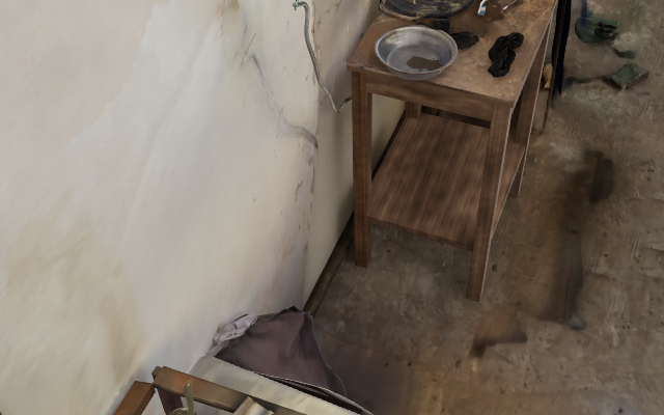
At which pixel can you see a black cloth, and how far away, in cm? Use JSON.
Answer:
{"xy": [500, 52], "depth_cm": 196.2}

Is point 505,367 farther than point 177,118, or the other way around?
point 505,367

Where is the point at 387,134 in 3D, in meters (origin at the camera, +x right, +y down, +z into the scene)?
(0.183, -0.241, 2.797)

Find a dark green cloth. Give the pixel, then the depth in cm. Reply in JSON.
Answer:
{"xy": [592, 28], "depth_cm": 326.4}

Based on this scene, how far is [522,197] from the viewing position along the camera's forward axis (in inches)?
106.27

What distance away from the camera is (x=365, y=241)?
243.0cm

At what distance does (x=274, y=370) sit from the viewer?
180.5 centimetres

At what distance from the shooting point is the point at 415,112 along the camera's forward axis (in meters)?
2.613

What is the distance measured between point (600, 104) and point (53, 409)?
2311 millimetres

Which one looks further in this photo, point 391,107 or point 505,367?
point 391,107

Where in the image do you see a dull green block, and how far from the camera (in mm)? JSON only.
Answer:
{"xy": [633, 71], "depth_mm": 3073}

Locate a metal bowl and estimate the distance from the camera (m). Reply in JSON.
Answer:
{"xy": [429, 52], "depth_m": 1.996}

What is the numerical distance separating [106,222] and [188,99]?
26.8 centimetres

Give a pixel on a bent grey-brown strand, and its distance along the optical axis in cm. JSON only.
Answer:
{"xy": [308, 47], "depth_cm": 170.2}

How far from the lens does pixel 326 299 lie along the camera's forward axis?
244.7cm

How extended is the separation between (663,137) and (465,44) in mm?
1197

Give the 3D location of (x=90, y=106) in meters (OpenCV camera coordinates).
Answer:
(-0.327, -0.137, 1.149)

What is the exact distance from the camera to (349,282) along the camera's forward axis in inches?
97.86

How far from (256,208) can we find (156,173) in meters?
0.477

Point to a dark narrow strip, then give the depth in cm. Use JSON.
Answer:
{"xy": [559, 70], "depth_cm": 272.5}

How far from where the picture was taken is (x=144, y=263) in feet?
4.612

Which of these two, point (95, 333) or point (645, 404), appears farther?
point (645, 404)

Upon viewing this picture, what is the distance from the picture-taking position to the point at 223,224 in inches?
66.03
